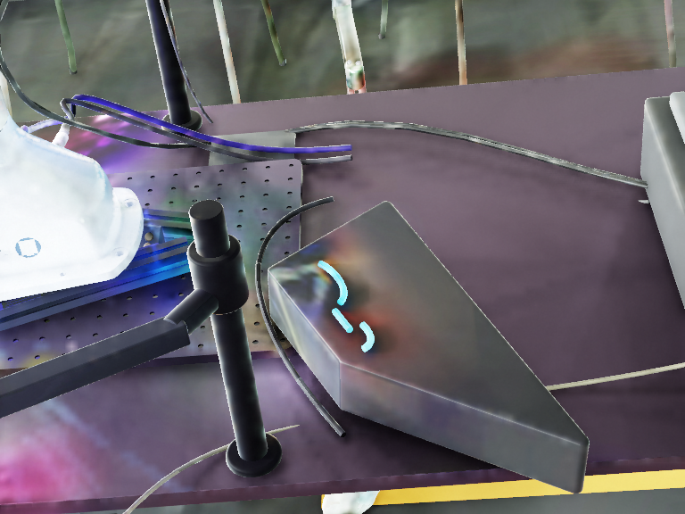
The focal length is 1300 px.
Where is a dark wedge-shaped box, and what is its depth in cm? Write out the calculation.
Position in the image: (413, 345)
Opposite edges: (374, 421), (492, 323)
Size in the image = √((492 − 374)² + (421 − 323)²) = 153 px
Real size ≈ 13.1 cm
Distance = focal length × real size / size in the image = 1300 × 13.1 / 153 = 111.3 cm
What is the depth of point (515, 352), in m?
1.086
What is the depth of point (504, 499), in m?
2.045
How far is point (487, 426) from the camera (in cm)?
103.9
